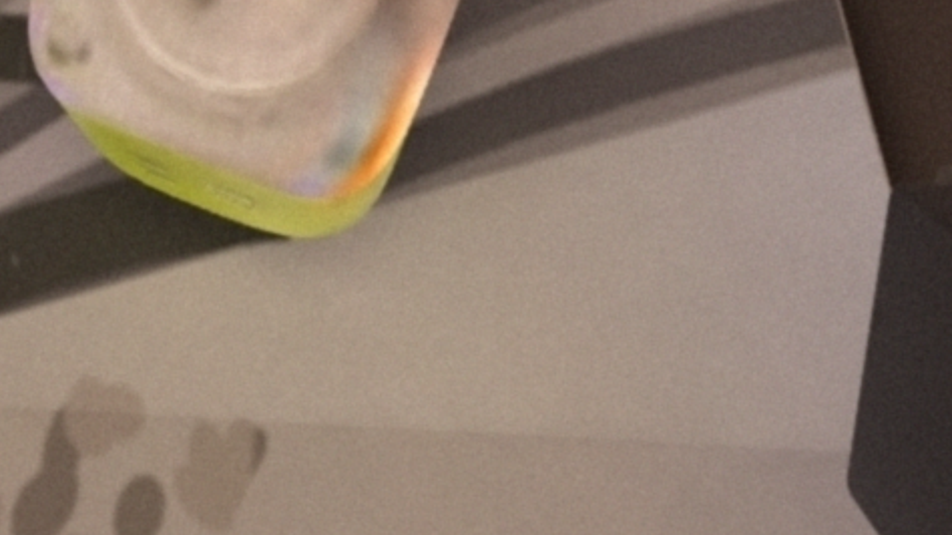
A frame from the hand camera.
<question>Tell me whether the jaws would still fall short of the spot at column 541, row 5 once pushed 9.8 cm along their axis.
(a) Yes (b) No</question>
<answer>a</answer>
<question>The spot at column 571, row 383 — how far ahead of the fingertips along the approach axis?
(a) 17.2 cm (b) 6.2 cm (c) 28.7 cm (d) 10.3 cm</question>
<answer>a</answer>
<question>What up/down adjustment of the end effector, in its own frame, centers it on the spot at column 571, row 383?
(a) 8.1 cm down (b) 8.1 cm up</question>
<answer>a</answer>
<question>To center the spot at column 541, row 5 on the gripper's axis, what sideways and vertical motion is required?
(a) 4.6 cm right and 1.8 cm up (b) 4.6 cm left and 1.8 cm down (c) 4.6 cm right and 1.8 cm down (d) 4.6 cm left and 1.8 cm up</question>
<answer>c</answer>
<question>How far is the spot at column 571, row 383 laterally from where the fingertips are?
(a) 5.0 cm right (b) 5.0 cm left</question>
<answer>a</answer>
